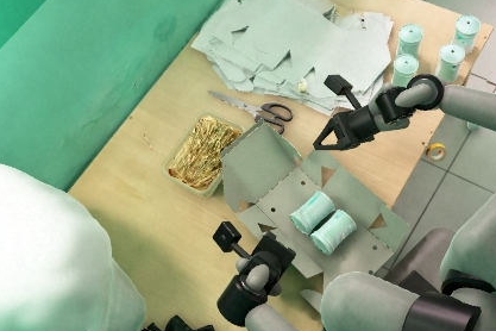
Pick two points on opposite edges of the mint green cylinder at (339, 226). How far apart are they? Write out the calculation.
Physical span ≈ 6.3 cm
Endpoints: (327, 239), (349, 216)
Span in the image = √((349 - 327)² + (239 - 216)²) = 32 px
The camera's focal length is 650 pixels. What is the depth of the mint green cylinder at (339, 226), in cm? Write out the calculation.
Depth = focal length · physical span / span in the image = 650 · 6.3 / 32 = 128.0 cm
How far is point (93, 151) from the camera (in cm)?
146.3
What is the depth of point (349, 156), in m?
1.382
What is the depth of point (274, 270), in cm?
105.5
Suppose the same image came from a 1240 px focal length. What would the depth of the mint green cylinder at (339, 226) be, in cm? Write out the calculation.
Depth = focal length · physical span / span in the image = 1240 · 6.3 / 32 = 244.1 cm
